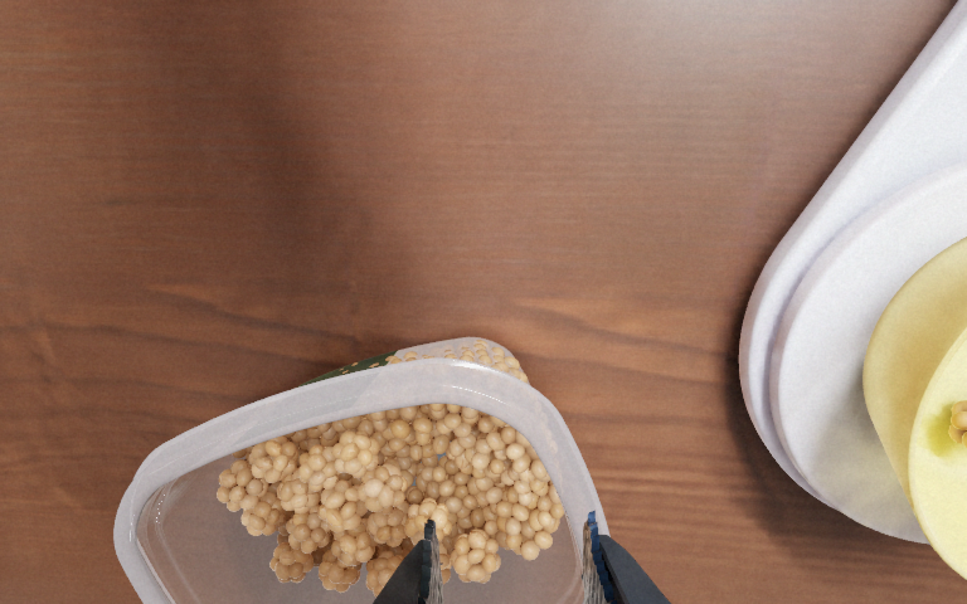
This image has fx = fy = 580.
Does reaching the surface at (747, 486) mean moving the hand left or right? -> Right.
Tell me the sideways offset of the surface at (108, 165) relative to the end effector. -> Left 157mm.
How far is the surface at (747, 486) in front of your fingers, counting only the gripper's forward direction? -> 102mm.
